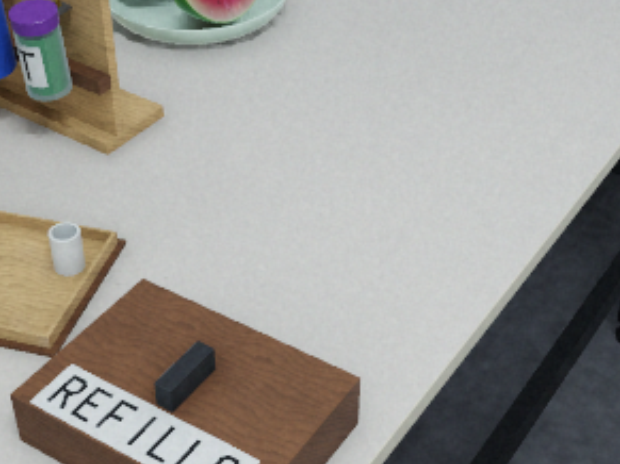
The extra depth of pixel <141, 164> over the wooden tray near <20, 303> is 5.8 in.
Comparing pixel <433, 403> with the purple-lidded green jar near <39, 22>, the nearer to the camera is the purple-lidded green jar near <39, 22>.
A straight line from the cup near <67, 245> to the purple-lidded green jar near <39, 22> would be 7.4 in long.
